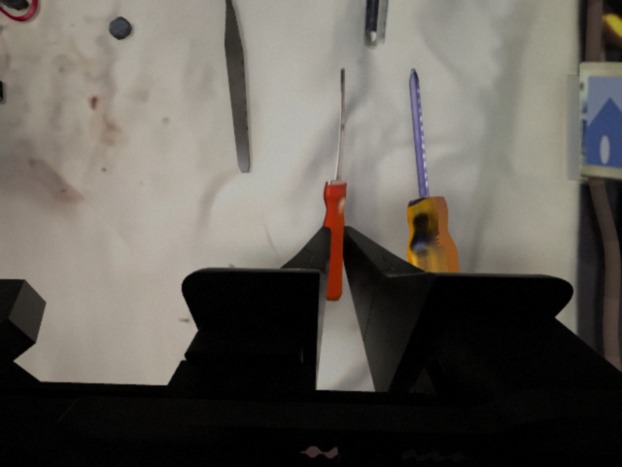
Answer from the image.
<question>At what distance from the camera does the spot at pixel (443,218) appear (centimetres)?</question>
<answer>Depth: 10.9 cm.</answer>
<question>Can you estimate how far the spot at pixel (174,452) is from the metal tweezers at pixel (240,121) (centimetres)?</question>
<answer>Just about 13.9 cm.</answer>
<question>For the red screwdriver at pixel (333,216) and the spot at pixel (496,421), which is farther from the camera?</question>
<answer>The more distant is the red screwdriver at pixel (333,216).</answer>
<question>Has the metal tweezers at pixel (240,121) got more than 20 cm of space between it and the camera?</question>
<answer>No.</answer>
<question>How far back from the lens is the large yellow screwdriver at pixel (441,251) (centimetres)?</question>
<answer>It's 10.5 cm away.</answer>
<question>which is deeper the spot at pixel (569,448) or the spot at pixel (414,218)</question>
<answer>The spot at pixel (414,218) is deeper.</answer>
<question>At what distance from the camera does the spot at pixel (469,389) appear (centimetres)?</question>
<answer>Around 3.4 cm.</answer>
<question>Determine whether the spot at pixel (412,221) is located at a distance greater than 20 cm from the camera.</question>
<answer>No.</answer>
